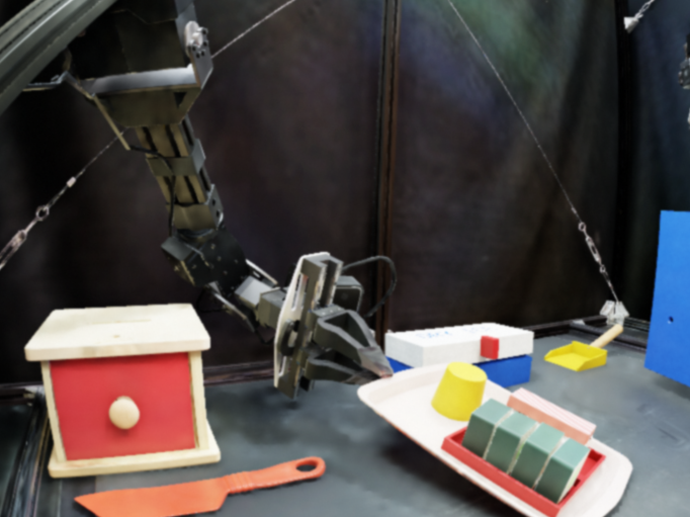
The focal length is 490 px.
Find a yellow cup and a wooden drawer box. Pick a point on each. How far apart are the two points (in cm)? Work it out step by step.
Yellow cup: pixel (467, 378), depth ≈ 40.6 cm
Wooden drawer box: pixel (151, 327), depth ≈ 37.5 cm
Offset across the image ≈ 26.9 cm
Depth offset = 40.6 - 37.5 = 3.1 cm
Distance = √(offset across the image² + depth offset²) = √(26.9² + 3.1²) = 27.1 cm
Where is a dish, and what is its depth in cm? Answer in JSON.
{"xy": [489, 471], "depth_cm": 33.4}
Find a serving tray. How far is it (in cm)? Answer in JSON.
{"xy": [395, 393], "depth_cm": 43.0}
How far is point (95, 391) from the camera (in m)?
0.325
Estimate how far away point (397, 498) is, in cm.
34.4
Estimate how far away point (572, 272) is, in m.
0.918
